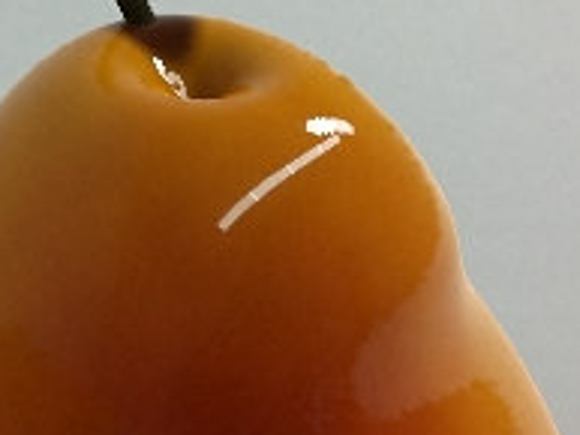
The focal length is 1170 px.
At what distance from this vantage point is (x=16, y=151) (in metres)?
0.093

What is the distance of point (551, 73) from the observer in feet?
1.107

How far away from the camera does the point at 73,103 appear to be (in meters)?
0.092

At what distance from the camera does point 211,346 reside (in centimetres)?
8.7

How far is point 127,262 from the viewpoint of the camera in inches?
3.42

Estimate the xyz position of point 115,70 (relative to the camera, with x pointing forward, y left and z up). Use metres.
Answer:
(0.095, 0.014, 0.012)

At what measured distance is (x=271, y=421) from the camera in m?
0.089

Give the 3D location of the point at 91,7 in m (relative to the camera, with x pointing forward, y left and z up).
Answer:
(0.357, 0.061, 0.065)

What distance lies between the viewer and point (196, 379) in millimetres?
88

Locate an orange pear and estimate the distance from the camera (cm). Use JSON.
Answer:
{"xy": [296, 430], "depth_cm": 9.0}

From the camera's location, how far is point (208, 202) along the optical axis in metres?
0.087
